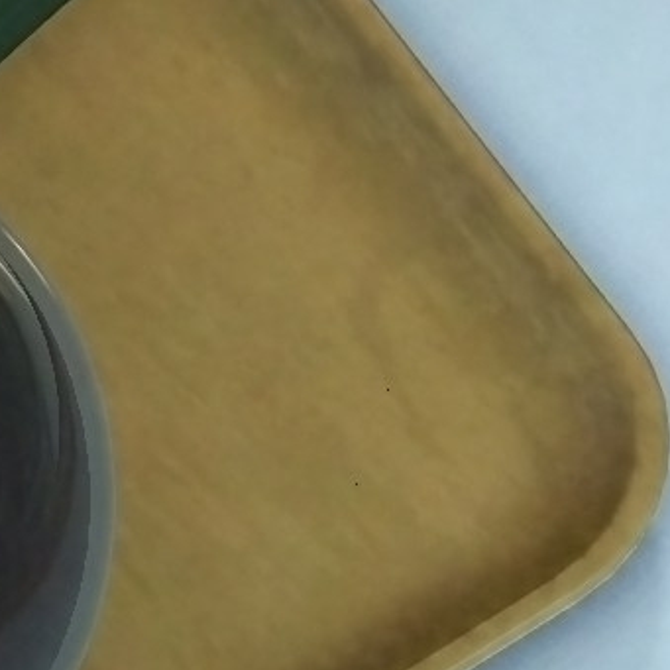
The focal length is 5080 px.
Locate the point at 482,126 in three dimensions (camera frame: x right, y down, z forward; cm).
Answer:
(1.9, -2.7, 65.8)

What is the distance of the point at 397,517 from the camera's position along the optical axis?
0.625m

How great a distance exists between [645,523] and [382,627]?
0.034 meters

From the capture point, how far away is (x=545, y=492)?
0.625 meters

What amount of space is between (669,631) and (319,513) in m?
0.045

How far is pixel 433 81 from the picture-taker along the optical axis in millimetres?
646

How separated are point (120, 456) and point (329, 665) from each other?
39 millimetres

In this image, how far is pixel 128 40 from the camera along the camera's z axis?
0.660 m

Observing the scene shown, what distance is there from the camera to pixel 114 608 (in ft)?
2.035

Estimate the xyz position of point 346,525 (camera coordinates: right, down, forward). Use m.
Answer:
(0.001, 0.023, 0.625)

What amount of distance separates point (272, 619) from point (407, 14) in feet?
0.302

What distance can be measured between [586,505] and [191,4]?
0.091 m

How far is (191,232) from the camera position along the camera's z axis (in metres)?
0.645

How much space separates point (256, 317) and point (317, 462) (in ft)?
0.072

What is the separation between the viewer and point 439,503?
626mm

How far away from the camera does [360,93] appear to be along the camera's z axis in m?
0.651

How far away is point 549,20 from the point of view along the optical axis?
66.6 centimetres

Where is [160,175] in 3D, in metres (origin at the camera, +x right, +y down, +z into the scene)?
(-0.022, -0.020, 0.650)
